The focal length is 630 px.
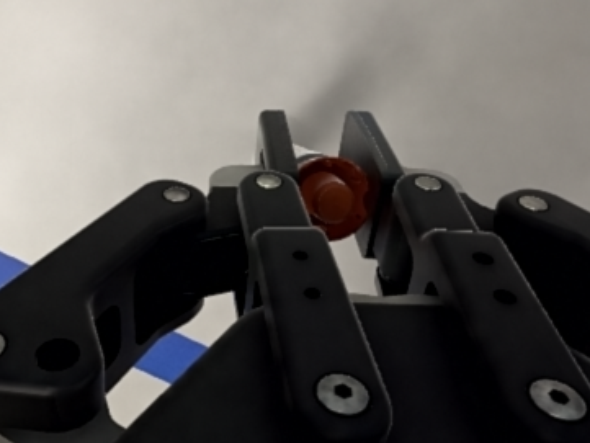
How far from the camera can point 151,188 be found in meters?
0.118

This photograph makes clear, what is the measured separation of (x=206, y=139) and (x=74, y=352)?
184 millimetres

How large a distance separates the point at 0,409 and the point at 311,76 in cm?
20.6

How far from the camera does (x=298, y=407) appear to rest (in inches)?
2.95

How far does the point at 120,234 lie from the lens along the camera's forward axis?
10.4cm

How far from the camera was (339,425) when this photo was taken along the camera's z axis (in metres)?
0.073

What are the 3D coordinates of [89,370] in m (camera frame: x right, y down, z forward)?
(-0.027, 0.019, 0.080)

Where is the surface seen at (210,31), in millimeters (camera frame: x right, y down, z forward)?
(-36, -77, 250)

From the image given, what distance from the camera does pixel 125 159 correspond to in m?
0.256

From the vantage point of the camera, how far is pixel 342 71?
0.860 ft

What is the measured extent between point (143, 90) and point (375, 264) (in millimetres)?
124

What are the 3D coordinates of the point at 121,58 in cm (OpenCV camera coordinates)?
(-7.2, -6.7, 24.7)

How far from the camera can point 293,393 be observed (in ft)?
0.251

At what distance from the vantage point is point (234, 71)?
25.5 cm

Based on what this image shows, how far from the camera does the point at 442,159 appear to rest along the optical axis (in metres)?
0.278
